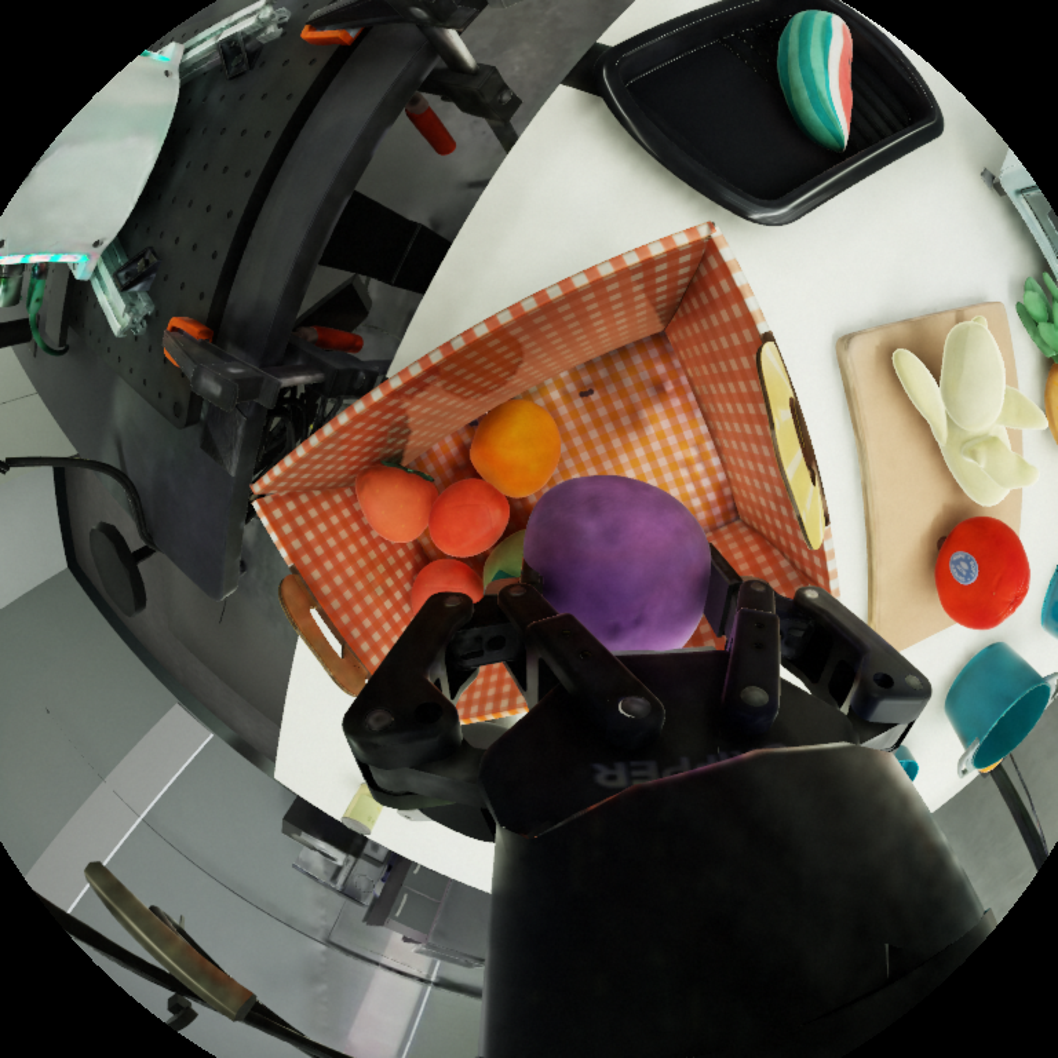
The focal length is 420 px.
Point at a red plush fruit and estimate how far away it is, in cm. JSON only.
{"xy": [460, 511], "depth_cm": 22.5}
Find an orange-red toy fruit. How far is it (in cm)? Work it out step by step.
Position in the image: (391, 507)
Edge pixels: (380, 535), (403, 467)
Apparent size = sqrt((403 - 380)^2 + (535 - 467)^2) = 72 px
Actual size: about 4.3 cm
Depth = focal length * actual size / apparent size = 420 * 4.3 / 72 = 25.1 cm
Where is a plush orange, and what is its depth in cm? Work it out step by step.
Position in the image: (511, 447)
Edge pixels: (489, 483), (546, 410)
Apparent size = sqrt((546 - 489)^2 + (483 - 410)^2) = 93 px
Actual size: about 5.1 cm
Depth = focal length * actual size / apparent size = 420 * 5.1 / 93 = 23.0 cm
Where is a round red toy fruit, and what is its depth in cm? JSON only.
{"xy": [984, 601], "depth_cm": 15.5}
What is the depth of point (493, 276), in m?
0.227
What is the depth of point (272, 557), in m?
1.373
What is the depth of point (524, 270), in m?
0.222
